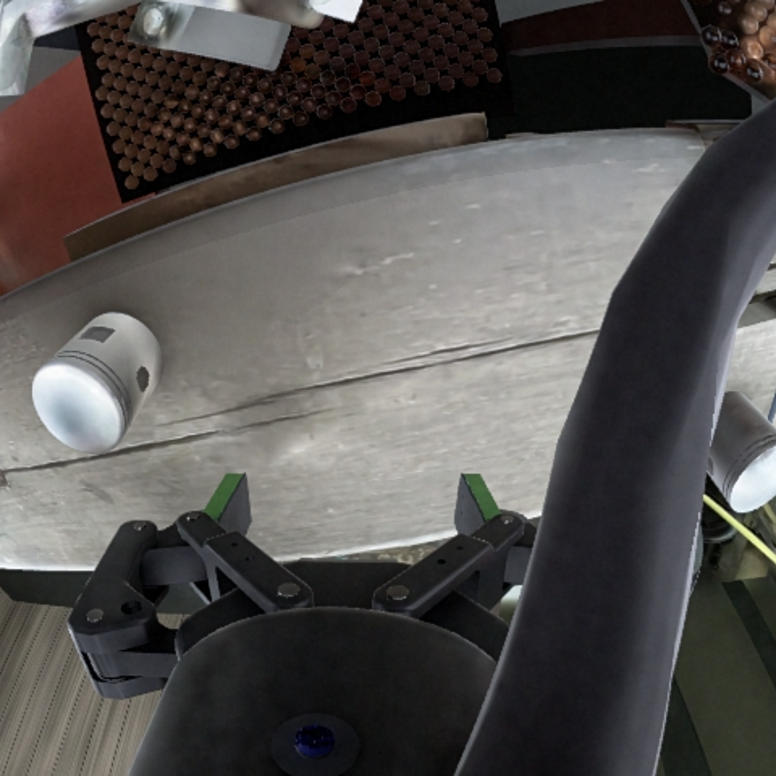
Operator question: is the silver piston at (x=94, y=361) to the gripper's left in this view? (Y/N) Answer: Y
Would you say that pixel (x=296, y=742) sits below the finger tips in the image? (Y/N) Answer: Y
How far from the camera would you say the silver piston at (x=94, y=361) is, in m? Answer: 0.244
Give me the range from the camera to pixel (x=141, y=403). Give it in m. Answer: 0.282
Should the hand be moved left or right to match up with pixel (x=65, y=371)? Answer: left
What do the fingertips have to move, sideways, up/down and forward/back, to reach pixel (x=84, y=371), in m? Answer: left 0.152 / up 0.045 / forward 0.038
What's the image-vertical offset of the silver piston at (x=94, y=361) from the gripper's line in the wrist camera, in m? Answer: up 0.049
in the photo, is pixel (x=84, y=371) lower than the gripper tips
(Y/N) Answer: N
